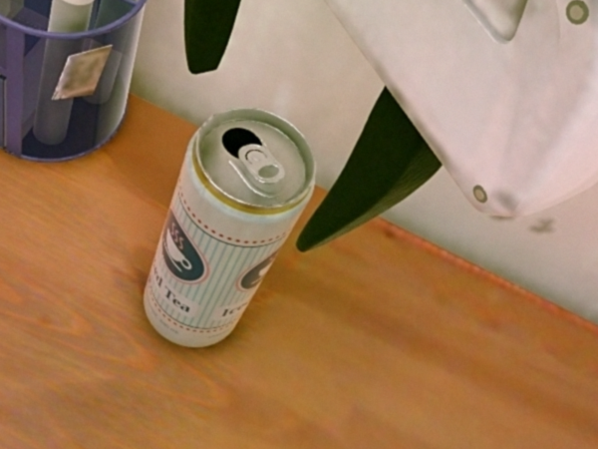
(1) distance camera the can seen at column 202, row 236
Solution: I'd estimate 333 mm.
(2) whats closer to the camera the surface at column 509, row 151 or the surface at column 87, row 389
Solution: Closer: the surface at column 509, row 151
(3) Estimate the real-world distance between the surface at column 509, row 151 and the surface at column 286, row 354.
Solution: That's roughly 284 mm.
(4) Checking: how far is the surface at column 587, row 390 from my camera right now?
Solution: 494 mm or so.
(5) How far does the surface at column 389, row 126 lie from the point of view of this shot?
Solution: About 220 mm.
(6) The surface at column 286, row 354 is how far from the camera?
Solution: It's about 441 mm away.
(7) What depth would a depth sensor at the camera report for the surface at column 499, row 85?
Solution: Its depth is about 177 mm.
